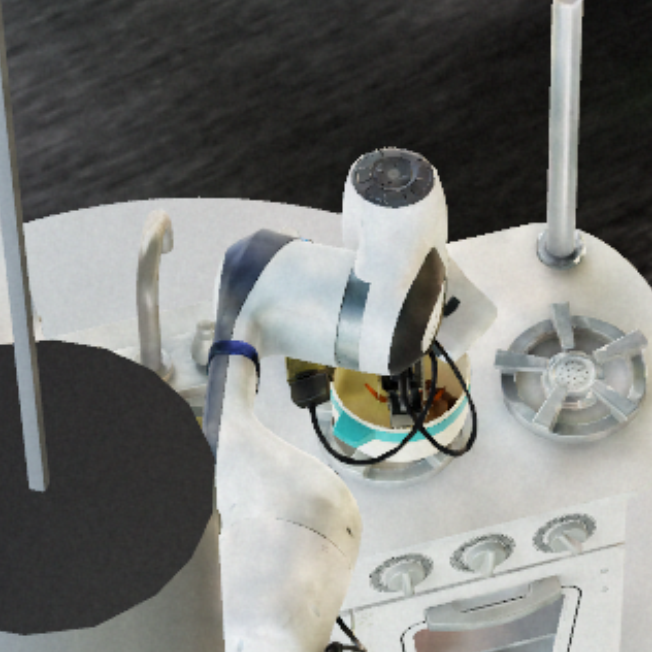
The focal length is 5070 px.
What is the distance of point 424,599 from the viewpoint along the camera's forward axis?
14.712ft

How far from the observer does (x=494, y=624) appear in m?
4.494

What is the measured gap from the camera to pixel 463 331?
4.227 meters

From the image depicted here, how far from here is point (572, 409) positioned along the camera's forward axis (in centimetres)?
447.8

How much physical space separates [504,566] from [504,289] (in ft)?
0.838

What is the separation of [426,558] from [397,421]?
152 millimetres

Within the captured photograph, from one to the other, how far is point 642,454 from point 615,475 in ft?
0.106

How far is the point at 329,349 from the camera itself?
4.124 meters

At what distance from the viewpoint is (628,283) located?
4.555m

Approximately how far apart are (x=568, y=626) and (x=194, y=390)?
0.413 meters

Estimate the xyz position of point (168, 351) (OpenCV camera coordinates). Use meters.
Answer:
(-0.140, 0.023, 4.502)

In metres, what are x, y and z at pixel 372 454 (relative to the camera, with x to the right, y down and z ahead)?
(0.040, 0.112, 4.410)

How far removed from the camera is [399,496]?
442.9cm

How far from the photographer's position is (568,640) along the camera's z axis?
4.614 meters

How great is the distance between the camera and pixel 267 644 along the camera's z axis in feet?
12.828

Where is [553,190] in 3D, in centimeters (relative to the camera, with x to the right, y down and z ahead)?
(20.2, -12.0, 449.1)
